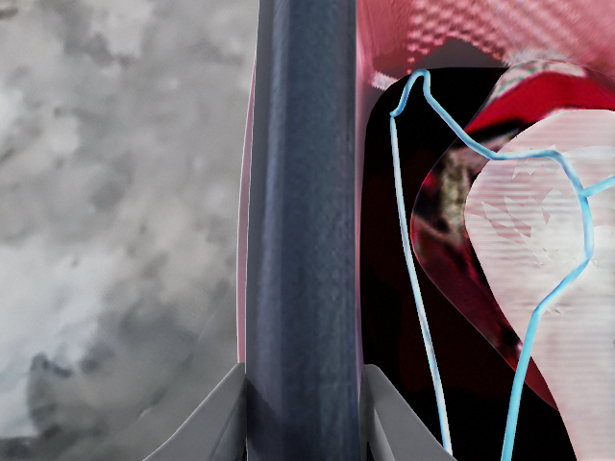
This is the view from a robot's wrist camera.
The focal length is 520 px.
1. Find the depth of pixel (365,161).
46.5 cm
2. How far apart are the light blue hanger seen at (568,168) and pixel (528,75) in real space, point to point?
12.9 cm
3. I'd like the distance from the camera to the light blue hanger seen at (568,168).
32.1 cm
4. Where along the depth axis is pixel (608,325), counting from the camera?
33.1 cm
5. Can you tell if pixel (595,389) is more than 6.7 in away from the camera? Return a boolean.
true
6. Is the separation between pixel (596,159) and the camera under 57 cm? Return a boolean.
true
